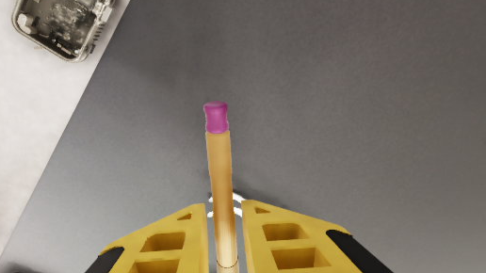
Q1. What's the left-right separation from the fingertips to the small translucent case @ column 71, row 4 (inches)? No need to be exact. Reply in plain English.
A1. To line the gripper up with the small translucent case @ column 71, row 4, it needs to move 3 in to the left.

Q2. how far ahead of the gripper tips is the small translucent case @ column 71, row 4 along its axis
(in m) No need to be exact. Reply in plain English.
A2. The along-axis distance from the fingertips to the small translucent case @ column 71, row 4 works out to 0.05 m.

